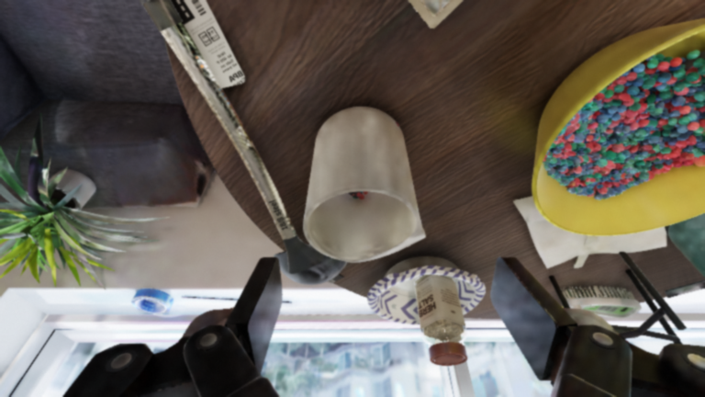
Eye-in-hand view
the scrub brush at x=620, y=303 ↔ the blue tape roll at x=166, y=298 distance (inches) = 38.4
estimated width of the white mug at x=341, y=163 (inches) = 2.9
